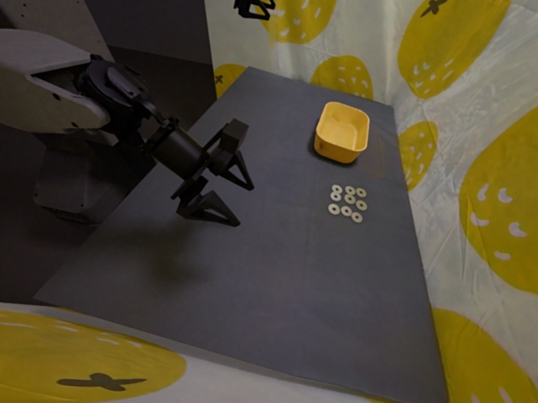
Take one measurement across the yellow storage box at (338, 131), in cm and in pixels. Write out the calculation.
Actual size ≈ 16.5 cm
Edges: (317, 124), (367, 141)
Apparent size = √((367 - 317)² + (141 - 124)²) = 53 px
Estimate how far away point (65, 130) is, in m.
0.223
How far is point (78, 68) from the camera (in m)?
0.253
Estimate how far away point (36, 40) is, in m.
0.213
